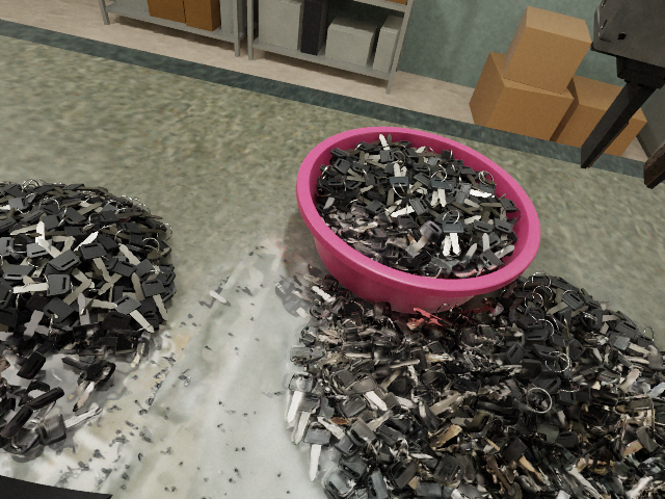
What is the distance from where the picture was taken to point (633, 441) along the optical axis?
44.4 centimetres

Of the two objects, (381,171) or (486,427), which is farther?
(381,171)

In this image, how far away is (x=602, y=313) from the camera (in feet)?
1.736

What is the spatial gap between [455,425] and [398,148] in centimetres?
40.8

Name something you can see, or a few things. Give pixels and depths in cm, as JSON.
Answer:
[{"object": "keys", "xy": [59, 262], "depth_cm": 43.3}]

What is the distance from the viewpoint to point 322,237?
0.465 metres

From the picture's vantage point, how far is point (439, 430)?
41.4 cm

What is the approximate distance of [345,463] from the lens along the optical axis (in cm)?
38.6

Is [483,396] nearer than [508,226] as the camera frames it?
Yes

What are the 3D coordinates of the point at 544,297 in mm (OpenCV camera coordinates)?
(282, 64, 534)

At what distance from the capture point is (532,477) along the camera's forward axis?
375 mm

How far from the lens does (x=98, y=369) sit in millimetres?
411

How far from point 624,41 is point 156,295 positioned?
47.9 centimetres

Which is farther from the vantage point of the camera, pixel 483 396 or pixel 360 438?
pixel 483 396

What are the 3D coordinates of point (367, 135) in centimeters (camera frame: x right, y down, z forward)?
(5.5, -17.9, 63.4)

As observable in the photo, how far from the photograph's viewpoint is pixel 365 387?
0.415 meters

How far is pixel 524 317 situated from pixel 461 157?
0.885ft

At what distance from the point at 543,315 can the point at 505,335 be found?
8.3 cm
